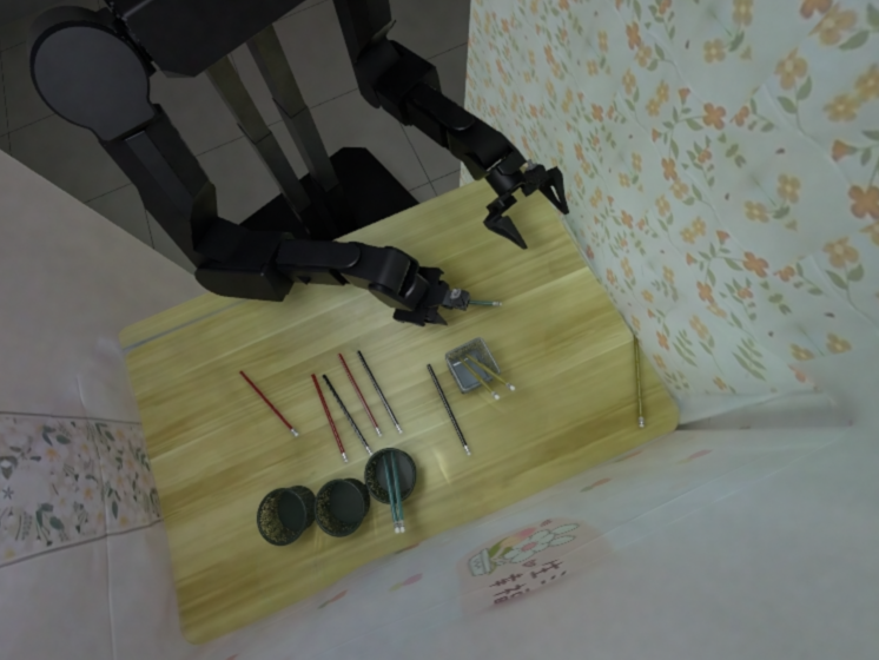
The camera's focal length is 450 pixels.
Confirm or deny: the round mesh holder located at (293, 503) is wider than 5 cm. Reply YES or NO.
=> YES
